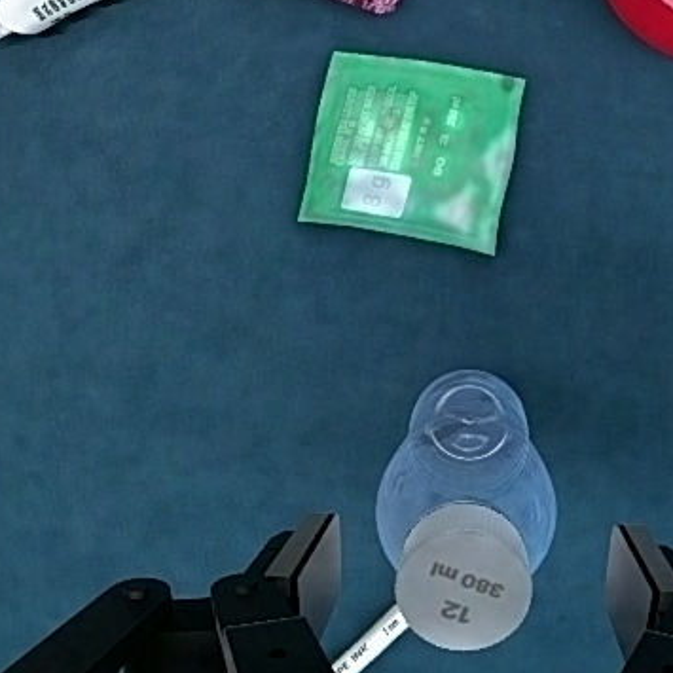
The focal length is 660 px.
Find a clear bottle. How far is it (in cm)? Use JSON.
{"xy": [471, 408], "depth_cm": 22.5}
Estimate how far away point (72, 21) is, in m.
0.295
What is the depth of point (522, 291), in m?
0.315
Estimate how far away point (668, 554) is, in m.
0.139
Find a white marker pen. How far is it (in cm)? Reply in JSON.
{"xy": [357, 662], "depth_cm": 34.5}
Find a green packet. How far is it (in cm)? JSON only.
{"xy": [364, 156], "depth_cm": 29.8}
